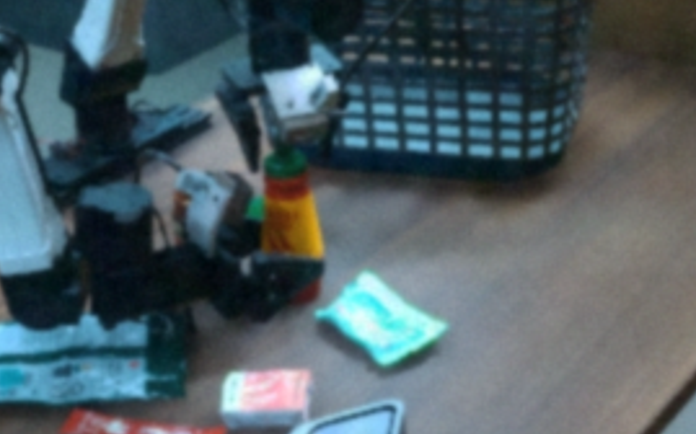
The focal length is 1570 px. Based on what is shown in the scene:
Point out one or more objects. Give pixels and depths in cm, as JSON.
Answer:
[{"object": "plastic basket", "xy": [513, 125], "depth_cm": 171.3}]

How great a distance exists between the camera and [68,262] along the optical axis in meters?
1.48

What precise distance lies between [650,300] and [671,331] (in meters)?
0.06

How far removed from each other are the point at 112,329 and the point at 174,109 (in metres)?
0.54

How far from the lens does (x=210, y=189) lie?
1.48 meters

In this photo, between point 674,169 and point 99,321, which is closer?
point 99,321

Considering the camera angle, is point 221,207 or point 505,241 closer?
point 221,207

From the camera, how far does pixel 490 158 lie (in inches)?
68.65

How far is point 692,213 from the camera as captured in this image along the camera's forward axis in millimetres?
1700

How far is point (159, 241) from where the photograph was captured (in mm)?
1712

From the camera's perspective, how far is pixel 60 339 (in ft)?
4.97

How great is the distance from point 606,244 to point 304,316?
1.106 ft

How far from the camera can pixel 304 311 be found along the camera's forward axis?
1570 mm

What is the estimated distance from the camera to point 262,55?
139.1 cm

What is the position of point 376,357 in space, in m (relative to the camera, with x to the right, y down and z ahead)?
(0.027, 0.131, 1.469)

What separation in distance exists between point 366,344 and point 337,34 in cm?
30.2

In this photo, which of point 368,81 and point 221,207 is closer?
point 221,207

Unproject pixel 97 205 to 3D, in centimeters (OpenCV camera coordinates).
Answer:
(-22.3, -1.1, 141.4)
